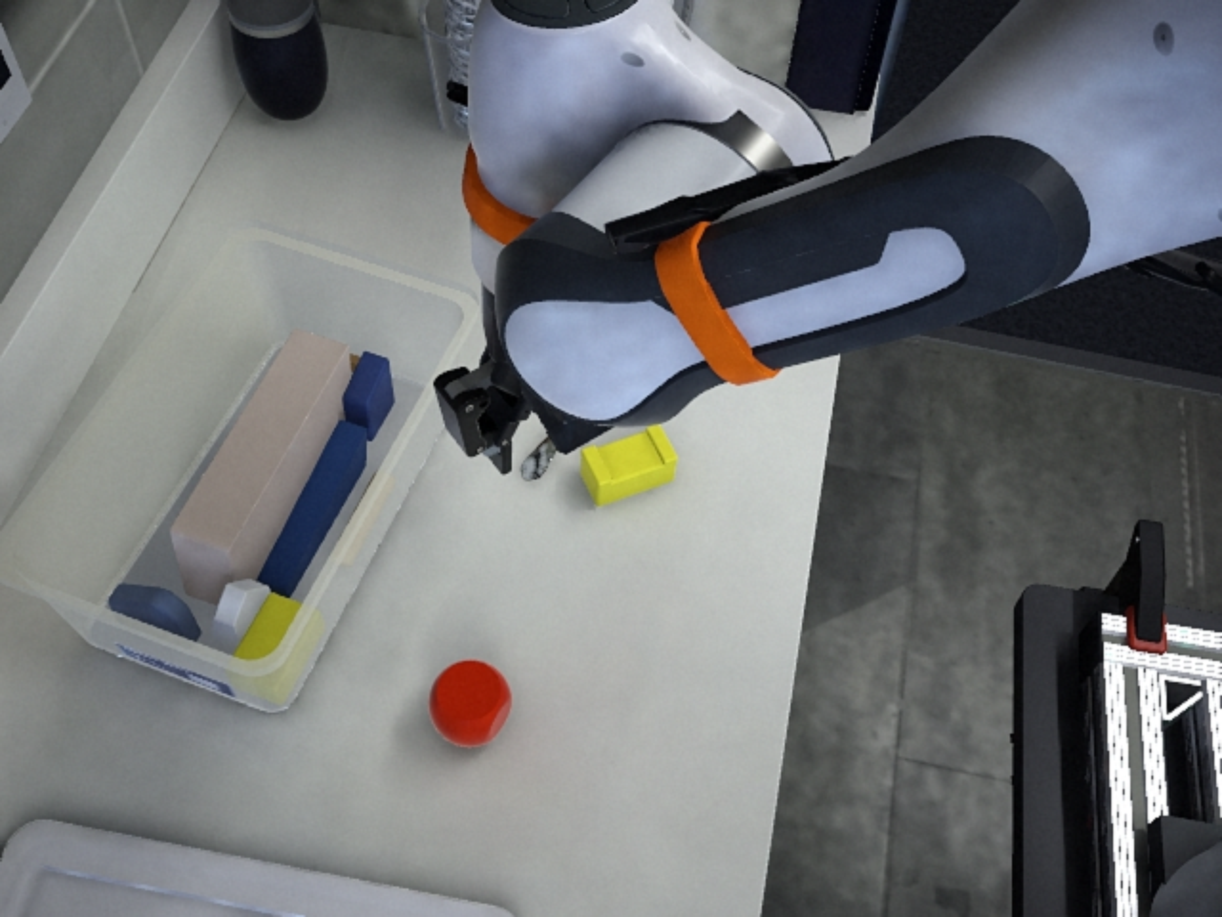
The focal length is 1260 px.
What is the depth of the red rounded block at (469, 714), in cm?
81.1
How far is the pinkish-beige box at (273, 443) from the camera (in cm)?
89.1
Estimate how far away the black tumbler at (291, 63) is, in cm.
109.0
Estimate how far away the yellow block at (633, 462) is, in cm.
95.2
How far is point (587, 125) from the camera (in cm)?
55.8
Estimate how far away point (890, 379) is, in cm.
219.7
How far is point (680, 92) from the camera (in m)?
0.539
